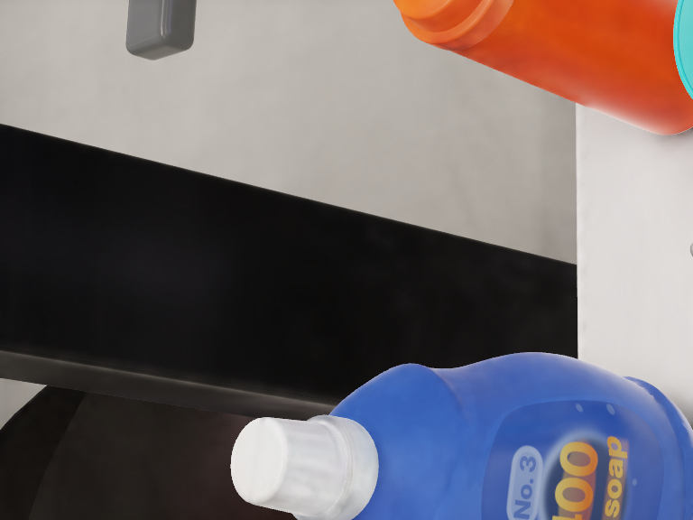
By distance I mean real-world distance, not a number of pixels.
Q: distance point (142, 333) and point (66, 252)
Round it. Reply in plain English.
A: Just about 4 centimetres.
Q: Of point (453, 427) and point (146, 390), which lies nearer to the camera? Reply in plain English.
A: The closer one is point (453, 427).
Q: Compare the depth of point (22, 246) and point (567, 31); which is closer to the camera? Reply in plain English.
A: Point (567, 31) is closest.
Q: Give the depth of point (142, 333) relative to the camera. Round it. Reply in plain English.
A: The camera is 76 centimetres from point (142, 333).
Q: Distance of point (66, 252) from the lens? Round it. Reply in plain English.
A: That's 74 centimetres.
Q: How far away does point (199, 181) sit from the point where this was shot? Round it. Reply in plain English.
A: That's 79 centimetres.
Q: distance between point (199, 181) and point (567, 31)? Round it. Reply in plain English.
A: approx 30 centimetres
